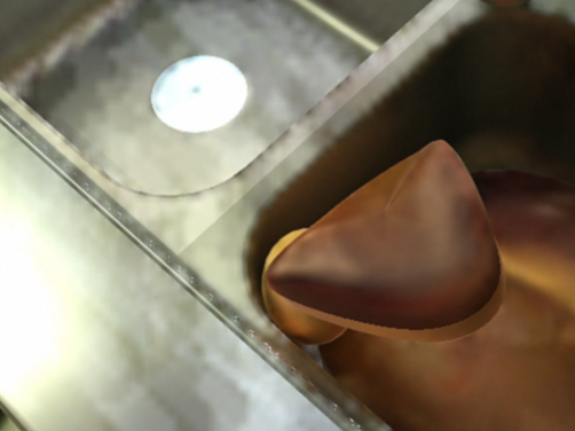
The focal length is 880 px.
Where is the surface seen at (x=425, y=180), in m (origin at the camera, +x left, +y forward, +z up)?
(-0.074, 0.473, 0.019)

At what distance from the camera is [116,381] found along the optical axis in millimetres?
497

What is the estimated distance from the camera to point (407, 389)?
1.745 feet

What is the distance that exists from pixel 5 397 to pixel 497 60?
422mm

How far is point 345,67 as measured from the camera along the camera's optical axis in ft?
2.648

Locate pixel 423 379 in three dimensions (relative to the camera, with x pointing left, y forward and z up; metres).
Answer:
(-0.083, 0.534, -0.100)

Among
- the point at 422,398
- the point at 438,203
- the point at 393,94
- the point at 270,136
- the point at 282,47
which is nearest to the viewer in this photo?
the point at 438,203

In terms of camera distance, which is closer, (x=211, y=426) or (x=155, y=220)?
(x=211, y=426)

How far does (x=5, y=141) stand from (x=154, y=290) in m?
0.157

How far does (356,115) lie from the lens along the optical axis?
58.8cm

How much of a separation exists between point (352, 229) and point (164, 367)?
13.3 cm

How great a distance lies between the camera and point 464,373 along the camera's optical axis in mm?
536

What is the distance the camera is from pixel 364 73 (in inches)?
23.81

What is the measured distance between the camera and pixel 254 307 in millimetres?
522

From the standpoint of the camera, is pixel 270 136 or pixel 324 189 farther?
pixel 270 136

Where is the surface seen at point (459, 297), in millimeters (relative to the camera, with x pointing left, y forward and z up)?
(-87, 442, -41)

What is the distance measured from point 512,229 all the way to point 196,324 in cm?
23.5

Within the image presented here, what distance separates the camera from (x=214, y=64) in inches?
32.24

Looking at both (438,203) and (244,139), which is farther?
(244,139)

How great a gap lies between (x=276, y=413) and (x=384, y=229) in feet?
0.382

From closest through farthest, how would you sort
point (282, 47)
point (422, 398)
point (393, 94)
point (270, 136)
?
point (422, 398) → point (393, 94) → point (270, 136) → point (282, 47)

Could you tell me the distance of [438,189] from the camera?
1.534ft

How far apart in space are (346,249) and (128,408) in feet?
0.492
